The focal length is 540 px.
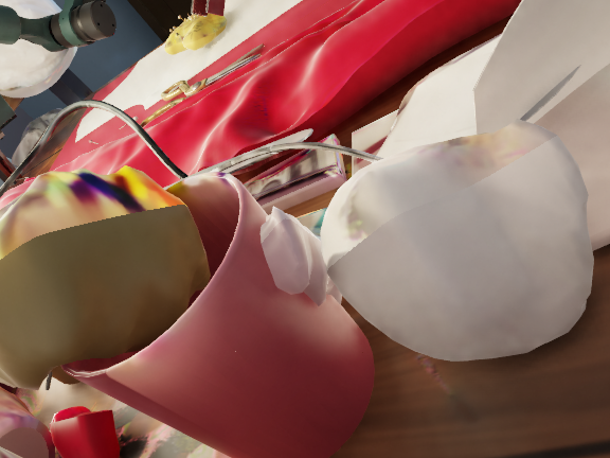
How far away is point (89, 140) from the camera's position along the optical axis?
788mm

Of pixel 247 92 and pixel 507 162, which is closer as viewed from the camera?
pixel 507 162

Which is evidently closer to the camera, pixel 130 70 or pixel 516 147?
pixel 516 147

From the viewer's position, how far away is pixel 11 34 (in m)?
0.858

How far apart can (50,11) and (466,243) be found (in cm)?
112.5

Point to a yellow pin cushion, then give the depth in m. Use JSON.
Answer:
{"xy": [204, 34], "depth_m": 0.735}

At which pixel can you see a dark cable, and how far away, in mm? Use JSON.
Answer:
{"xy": [9, 181], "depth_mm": 425}

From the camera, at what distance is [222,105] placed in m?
0.498

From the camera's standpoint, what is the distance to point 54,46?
949mm

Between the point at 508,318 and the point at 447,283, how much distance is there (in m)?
0.031

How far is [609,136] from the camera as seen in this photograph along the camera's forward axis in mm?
247

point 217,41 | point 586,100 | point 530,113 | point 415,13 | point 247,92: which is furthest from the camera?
point 217,41

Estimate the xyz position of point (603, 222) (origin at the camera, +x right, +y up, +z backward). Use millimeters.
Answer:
(121, 3, -220)

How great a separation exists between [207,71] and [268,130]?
31.2 centimetres

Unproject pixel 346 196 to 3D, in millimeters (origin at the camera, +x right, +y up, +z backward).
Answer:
(16, 12, -207)

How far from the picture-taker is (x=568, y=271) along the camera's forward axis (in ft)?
0.630

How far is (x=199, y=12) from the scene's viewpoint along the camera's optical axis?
59.6 centimetres

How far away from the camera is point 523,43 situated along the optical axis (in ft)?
0.688

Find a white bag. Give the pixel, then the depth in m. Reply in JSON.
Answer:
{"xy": [423, 231], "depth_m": 0.184}

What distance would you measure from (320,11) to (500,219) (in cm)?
46.4
